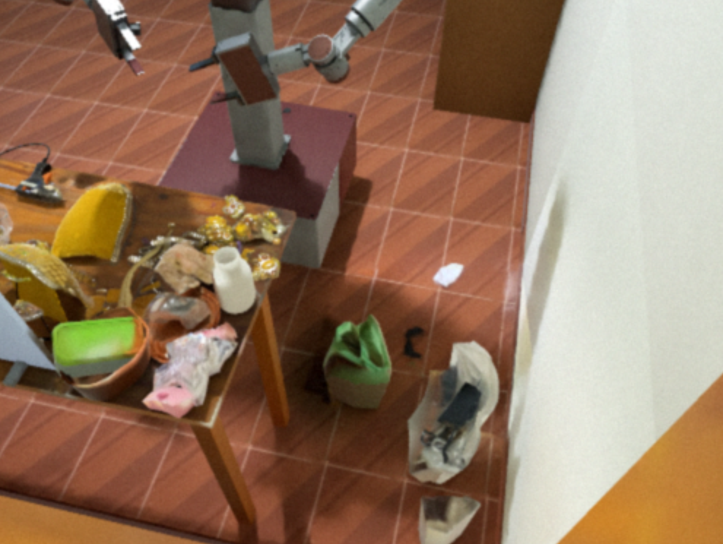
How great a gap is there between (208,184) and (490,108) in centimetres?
139.7

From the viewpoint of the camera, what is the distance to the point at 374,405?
1.992m

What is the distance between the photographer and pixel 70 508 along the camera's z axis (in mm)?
1760

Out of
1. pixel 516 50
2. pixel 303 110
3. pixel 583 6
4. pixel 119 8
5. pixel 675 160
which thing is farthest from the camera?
pixel 516 50

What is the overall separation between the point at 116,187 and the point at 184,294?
12.63 inches

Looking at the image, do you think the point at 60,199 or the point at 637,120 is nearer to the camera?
the point at 637,120

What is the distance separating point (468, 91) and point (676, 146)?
205.2 cm

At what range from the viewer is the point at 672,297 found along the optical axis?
805 millimetres

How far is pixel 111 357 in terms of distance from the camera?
1096 millimetres

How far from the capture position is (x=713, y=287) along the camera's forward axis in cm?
69.2

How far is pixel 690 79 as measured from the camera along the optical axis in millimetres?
896

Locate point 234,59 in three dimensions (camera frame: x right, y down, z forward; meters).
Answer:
(-0.282, -0.470, 1.409)

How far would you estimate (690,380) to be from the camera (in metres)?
0.705

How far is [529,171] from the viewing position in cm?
261.3

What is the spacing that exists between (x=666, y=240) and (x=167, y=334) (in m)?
0.880

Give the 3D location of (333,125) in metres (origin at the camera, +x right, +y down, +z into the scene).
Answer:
(-0.105, -0.553, 2.390)

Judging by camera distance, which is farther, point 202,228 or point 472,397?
point 472,397
